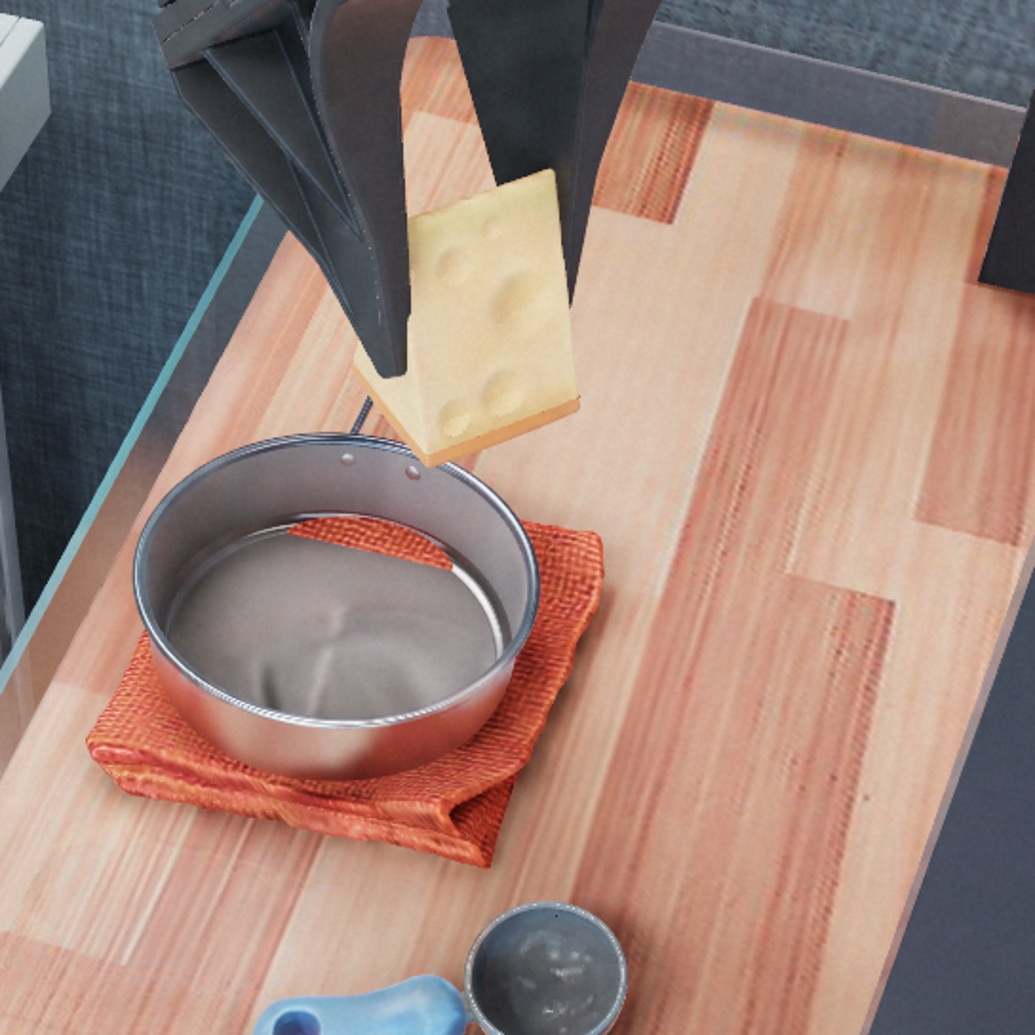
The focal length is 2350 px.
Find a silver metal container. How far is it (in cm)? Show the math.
Position in the image: (286, 636)
Edges: (158, 675), (525, 530)
Size in the image = sqrt((525 - 158)**2 + (675 - 530)**2) = 395 px
True size ~ 9.9 cm
Distance = focal length * true size / size in the image = 2350 * 9.9 / 395 = 58.9 cm
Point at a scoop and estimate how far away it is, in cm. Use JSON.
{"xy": [529, 988], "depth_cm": 53.5}
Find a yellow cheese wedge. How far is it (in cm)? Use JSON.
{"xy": [463, 320], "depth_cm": 48.0}
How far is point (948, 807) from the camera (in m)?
0.361
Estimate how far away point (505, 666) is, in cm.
55.6
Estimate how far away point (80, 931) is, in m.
0.540
